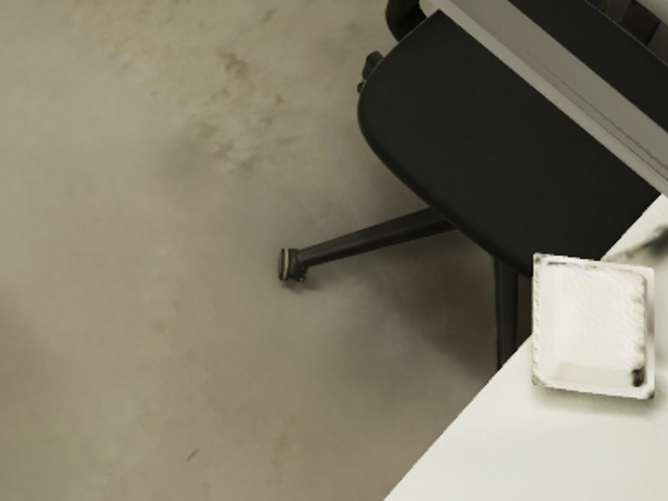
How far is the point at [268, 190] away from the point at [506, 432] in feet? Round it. 4 ft.
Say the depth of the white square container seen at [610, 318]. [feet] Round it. 11 ft.
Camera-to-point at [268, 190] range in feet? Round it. 15 ft.
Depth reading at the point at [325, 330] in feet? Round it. 14 ft.
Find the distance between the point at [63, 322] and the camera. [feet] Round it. 14 ft.
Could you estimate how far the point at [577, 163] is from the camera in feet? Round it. 13 ft.
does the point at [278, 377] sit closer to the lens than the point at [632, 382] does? No.
